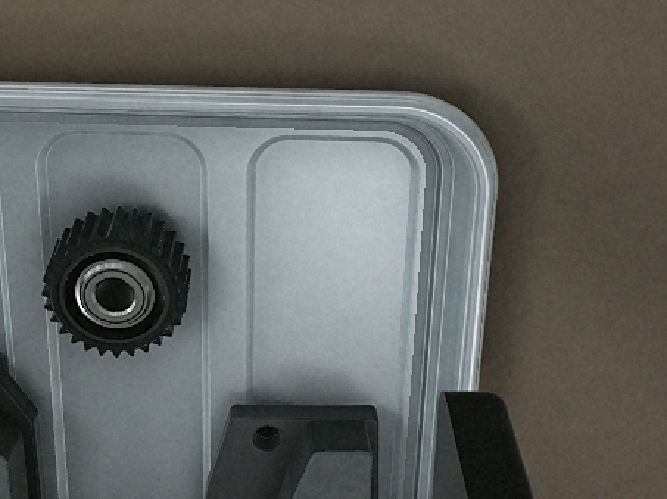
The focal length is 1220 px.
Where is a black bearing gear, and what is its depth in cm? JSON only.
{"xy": [100, 259], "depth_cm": 23.7}
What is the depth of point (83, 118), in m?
0.237
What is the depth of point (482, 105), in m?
0.236
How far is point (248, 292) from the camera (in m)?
0.252
